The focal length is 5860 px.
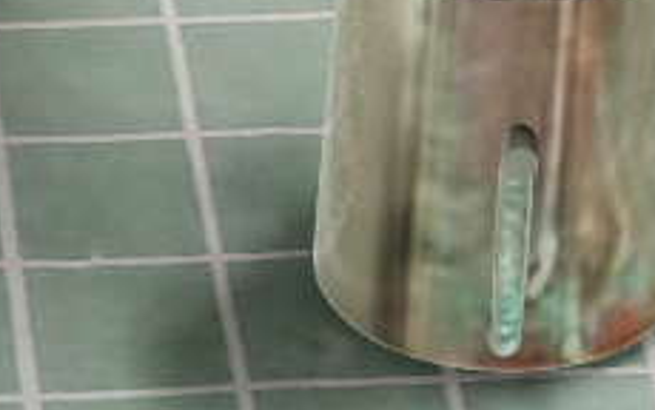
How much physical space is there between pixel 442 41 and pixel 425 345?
63 millimetres

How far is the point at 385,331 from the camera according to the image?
1098 mm

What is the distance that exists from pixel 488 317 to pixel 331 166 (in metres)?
0.042

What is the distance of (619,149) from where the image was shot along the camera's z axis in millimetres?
1079

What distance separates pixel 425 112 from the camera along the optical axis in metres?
1.073

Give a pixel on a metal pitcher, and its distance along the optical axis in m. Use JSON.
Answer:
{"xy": [437, 140], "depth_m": 1.074}

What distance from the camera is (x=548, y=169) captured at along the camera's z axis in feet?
3.524

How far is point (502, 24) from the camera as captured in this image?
3.477 feet

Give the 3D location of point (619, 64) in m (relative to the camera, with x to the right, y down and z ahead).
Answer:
(0.053, -0.026, 1.070)

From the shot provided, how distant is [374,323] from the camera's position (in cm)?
109.9

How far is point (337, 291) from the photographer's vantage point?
1.106 meters

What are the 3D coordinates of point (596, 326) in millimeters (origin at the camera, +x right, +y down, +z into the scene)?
(50, 23, 1094)

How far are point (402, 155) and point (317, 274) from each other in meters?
0.045

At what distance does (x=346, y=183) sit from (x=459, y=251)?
27mm

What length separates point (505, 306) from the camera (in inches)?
41.67
